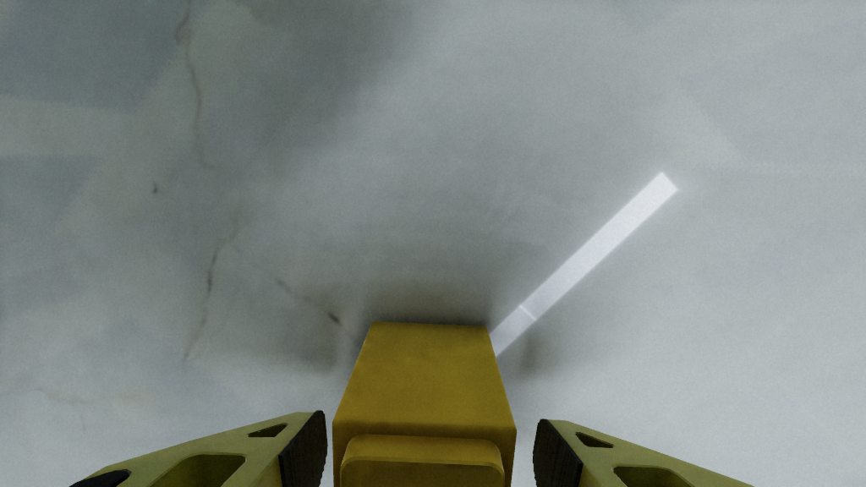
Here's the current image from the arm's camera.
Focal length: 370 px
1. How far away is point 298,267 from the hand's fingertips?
Approximately 5 centimetres.
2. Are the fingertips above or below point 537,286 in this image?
The fingertips appear below point 537,286 in the image.
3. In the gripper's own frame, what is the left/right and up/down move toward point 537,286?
The gripper should go 3 centimetres right and 3 centimetres up.
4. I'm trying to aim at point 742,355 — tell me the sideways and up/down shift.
Right 9 centimetres and up 1 centimetre.
